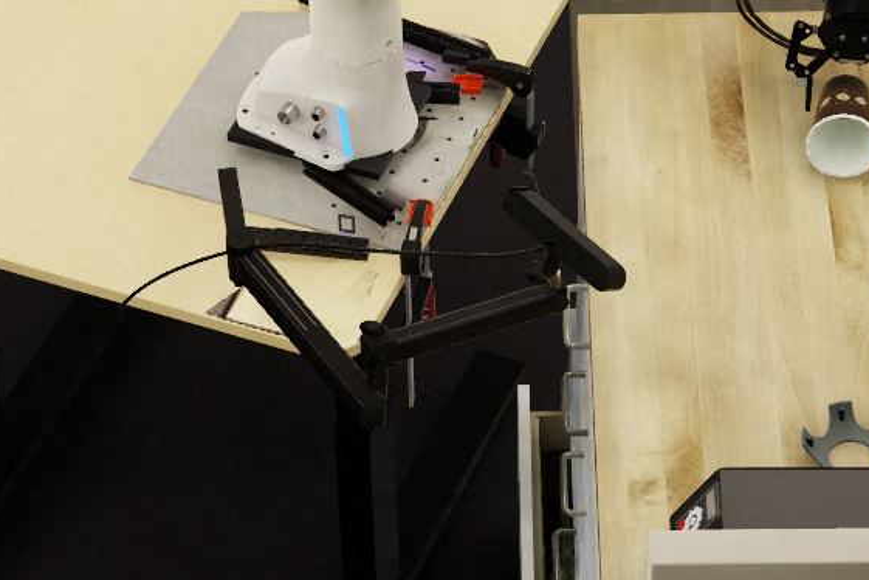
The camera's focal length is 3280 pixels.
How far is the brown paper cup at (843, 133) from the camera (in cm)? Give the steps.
Physical span ~ 12.5 cm
Endpoints: (843, 74), (843, 176)
Apparent span = 176 - 74 = 102 px
Depth = focal length * physical span / apparent span = 3280 * 12.5 / 102 = 402.0 cm
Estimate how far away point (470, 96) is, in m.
4.132
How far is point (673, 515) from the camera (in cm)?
338.2
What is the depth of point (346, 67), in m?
3.926
